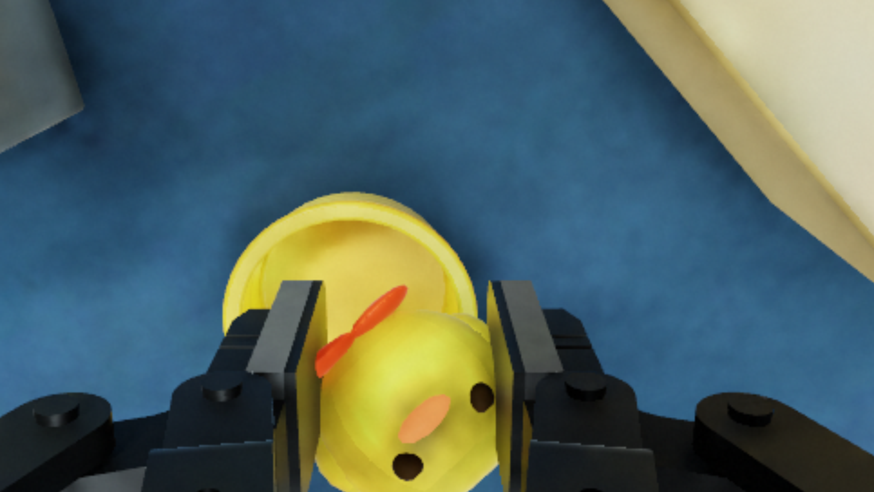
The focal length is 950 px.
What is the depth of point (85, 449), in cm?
10.7
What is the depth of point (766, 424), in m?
0.11
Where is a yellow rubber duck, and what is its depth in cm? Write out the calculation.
Pixel: (404, 453)
Edge pixels: (320, 397), (495, 397)
Size in the image = 495 - 320 = 175 px
True size ≈ 2.8 cm
Distance = focal length * true size / size in the image = 950 * 2.8 / 175 = 15.2 cm
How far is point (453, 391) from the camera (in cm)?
14.3
